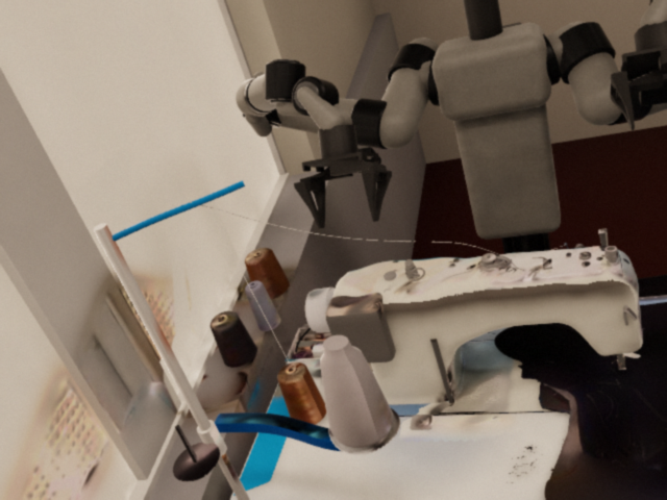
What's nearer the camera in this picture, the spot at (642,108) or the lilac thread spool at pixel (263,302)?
The spot at (642,108).
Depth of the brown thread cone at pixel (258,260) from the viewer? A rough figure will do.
1.5 m.
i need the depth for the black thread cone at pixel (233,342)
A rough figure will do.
1.4 m.
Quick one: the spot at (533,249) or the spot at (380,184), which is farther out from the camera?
The spot at (533,249).
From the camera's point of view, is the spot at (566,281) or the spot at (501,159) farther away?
The spot at (501,159).
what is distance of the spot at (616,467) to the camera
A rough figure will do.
0.9 m.
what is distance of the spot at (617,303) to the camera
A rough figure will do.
1.0 m.
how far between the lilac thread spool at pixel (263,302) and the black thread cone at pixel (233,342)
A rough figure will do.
0.1 m.
